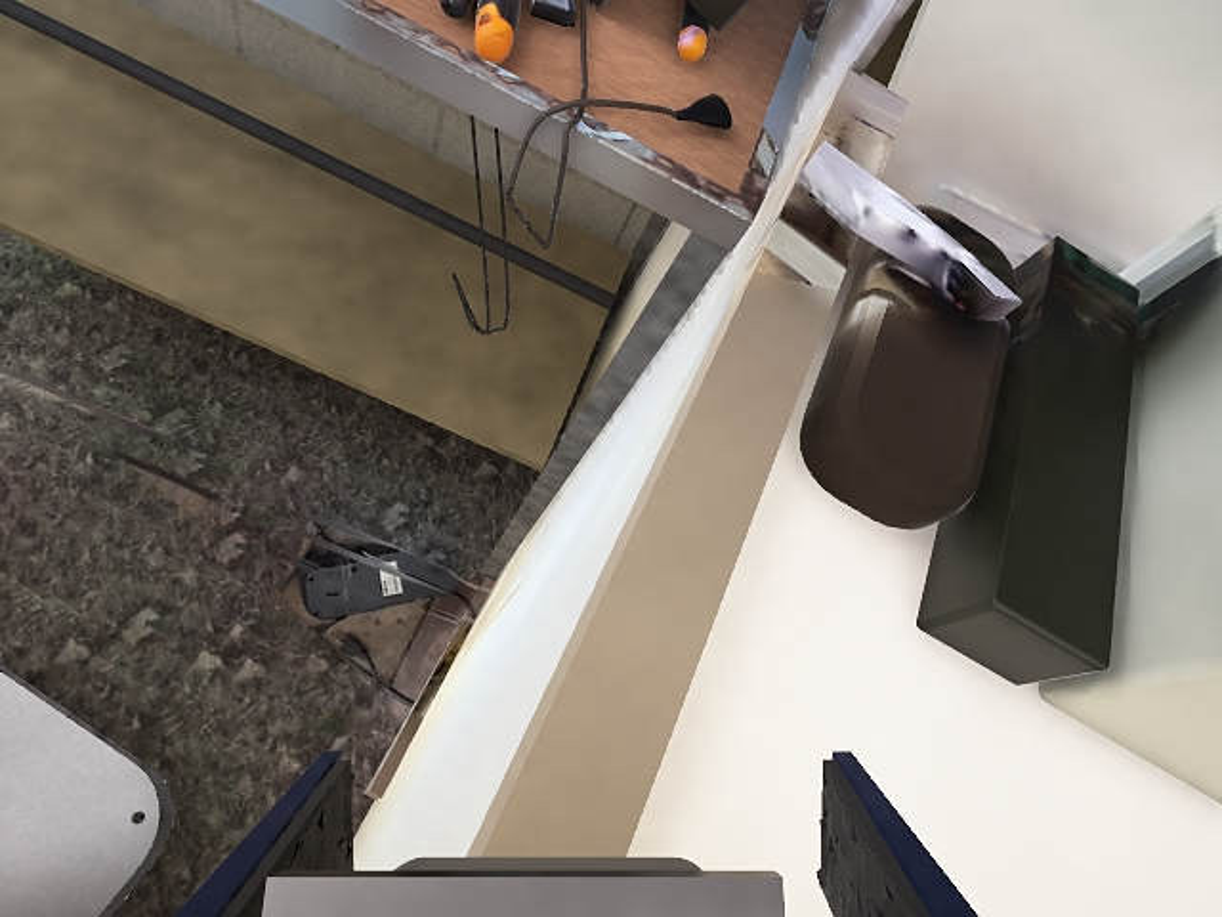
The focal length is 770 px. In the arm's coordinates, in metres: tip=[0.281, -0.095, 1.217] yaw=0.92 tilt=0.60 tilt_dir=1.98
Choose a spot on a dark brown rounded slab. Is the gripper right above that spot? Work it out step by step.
Dark brown rounded slab: pixel (904, 465)
Going straight down, the gripper lands at: (363, 810)
Error right in the image: about 0.199 m
Error up in the image: about 0.155 m
Image right, in the arm's axes = (cos(yaw), sin(yaw)) = (cos(0.92), sin(0.92)) = (0.606, 0.796)
Image up, in the arm's axes = (-sin(yaw), cos(yaw)) = (-0.796, 0.606)
Move = error right * image right + error up * image up = 0.199 * (0.606, 0.796) + 0.155 * (-0.796, 0.606) = (-0.003, 0.252) m
Goal = tip + move = (0.281, -0.095) + (-0.003, 0.252) = (0.278, 0.157) m
Length of the move = sqrt((-0.003)^2 + 0.252^2) = 0.252 m
Lined up (within 0.02 m)? 0.252 >= 0.02, so no
